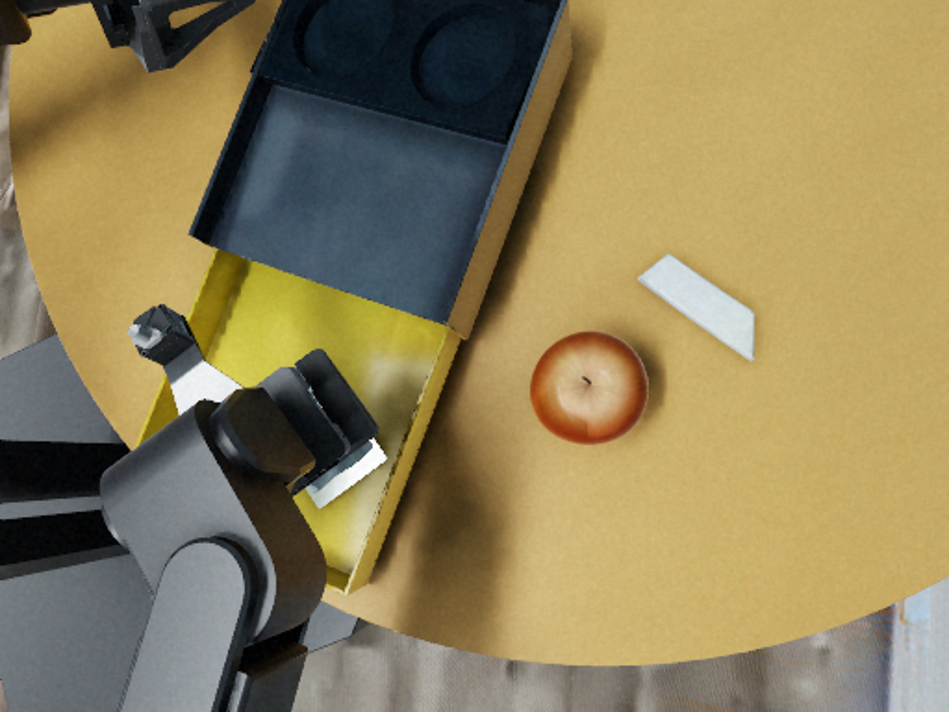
How far off is the red apple near (575, 401) from whoever took this picture?

495 millimetres

Tell me how long the white slanted slab near (686, 290) is, end to end.

90 millimetres

I'm curious how wide the red apple near (575, 401) is.

79 millimetres

